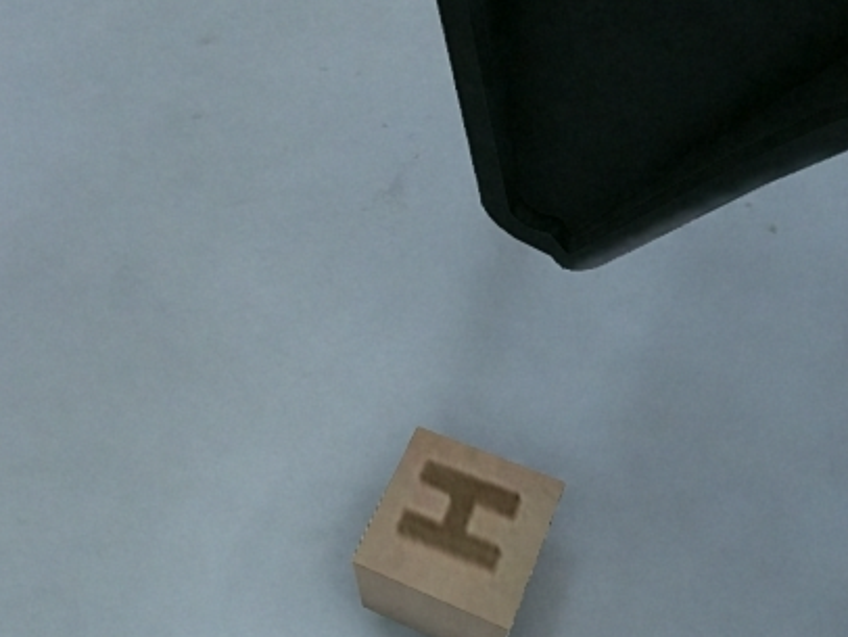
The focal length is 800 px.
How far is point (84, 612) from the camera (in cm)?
16.8
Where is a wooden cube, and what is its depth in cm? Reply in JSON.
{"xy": [431, 541], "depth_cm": 14.0}
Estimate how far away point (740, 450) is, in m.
0.18
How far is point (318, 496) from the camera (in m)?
0.18
